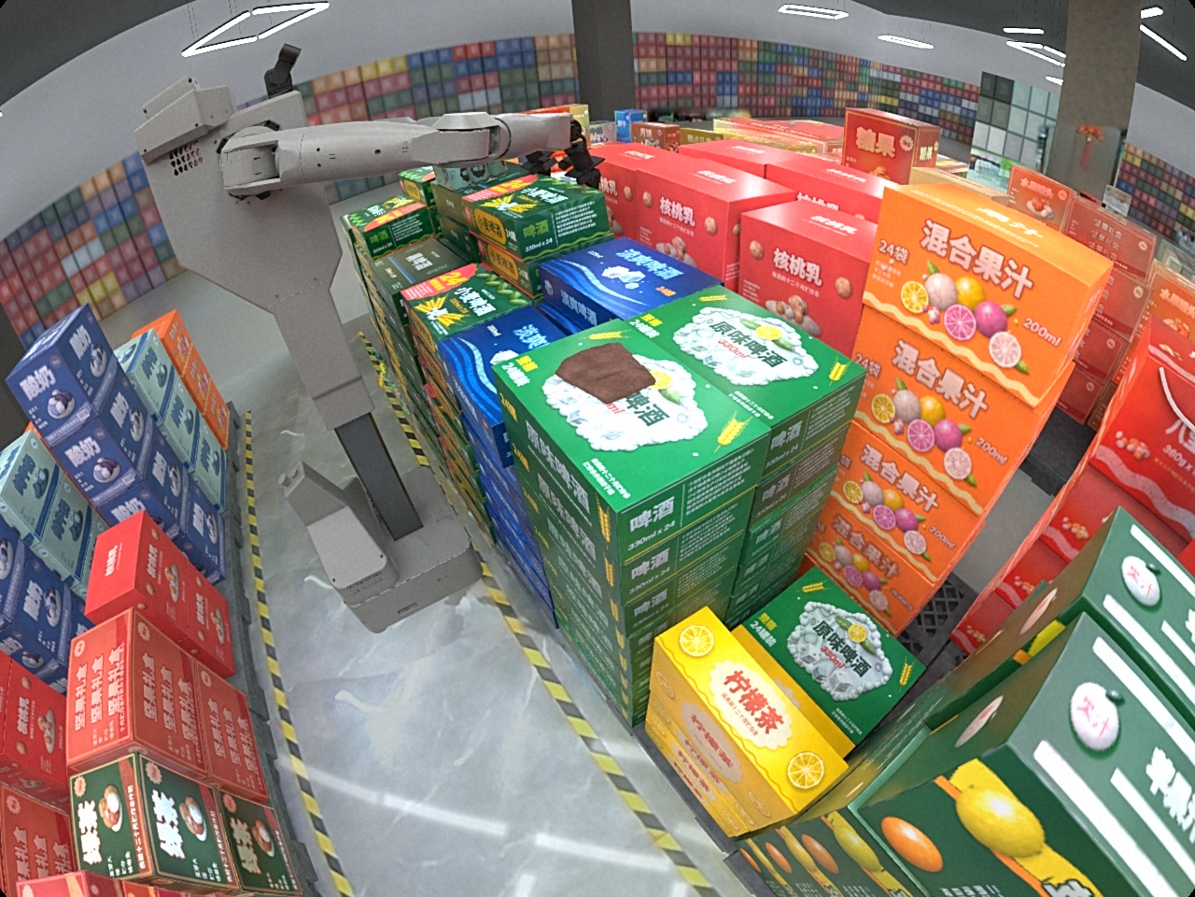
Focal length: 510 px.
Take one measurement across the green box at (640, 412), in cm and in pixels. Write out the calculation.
Real size ≈ 29.1 cm
Opposite edges: (553, 482), (694, 371)
Size in the image = √((694 − 553)² + (482 − 371)²) = 179 px
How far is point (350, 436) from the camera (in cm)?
138.6
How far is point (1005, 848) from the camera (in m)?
0.212
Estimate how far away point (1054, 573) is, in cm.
93.0
